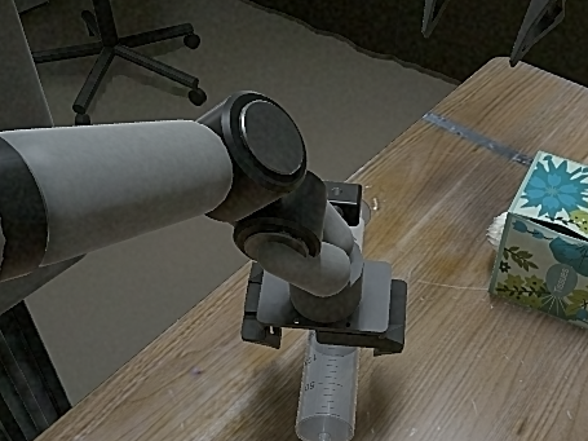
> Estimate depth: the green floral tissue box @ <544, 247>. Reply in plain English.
668 mm from the camera.
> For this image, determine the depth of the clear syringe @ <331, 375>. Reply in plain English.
About 614 mm.
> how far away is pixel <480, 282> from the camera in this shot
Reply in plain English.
It's about 756 mm away.
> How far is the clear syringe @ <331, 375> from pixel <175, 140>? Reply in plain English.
The distance is about 287 mm.
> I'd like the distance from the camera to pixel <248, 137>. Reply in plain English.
Maybe 431 mm.
